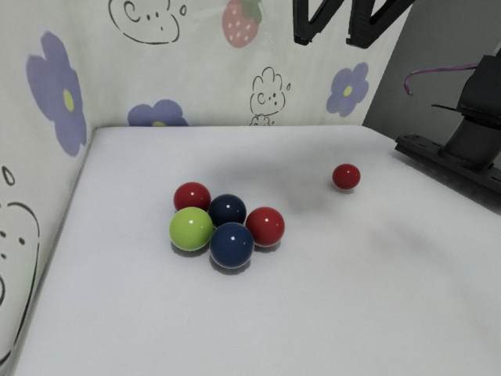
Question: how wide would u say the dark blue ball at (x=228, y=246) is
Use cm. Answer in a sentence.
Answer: The span of the dark blue ball at (x=228, y=246) from edge to edge is 3.4 cm.

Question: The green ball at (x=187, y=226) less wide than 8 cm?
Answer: Yes

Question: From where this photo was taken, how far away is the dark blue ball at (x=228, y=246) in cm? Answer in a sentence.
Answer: Seen from the camera, the dark blue ball at (x=228, y=246) lies at a depth of 16.3 cm.

